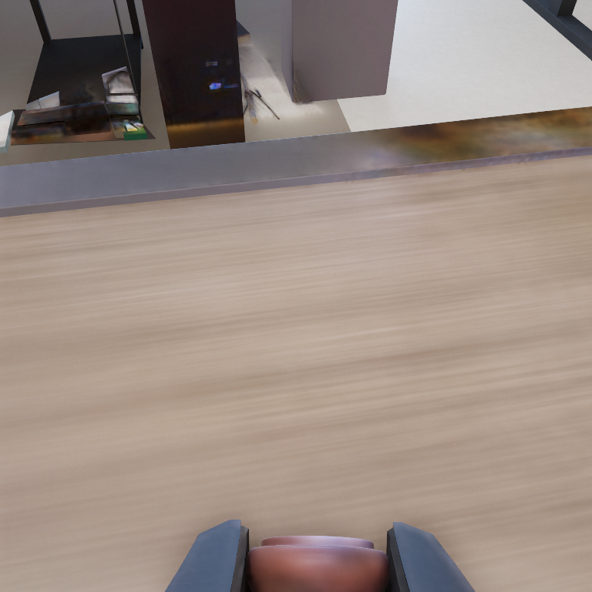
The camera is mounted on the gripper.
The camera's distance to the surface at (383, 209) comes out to 24.9 centimetres.
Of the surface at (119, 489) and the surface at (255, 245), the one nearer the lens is the surface at (119, 489).
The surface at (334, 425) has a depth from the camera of 17.7 centimetres.
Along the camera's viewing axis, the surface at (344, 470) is 16.7 centimetres out.
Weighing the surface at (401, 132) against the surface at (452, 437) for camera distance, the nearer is the surface at (452, 437).
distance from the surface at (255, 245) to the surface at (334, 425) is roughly 8.8 centimetres
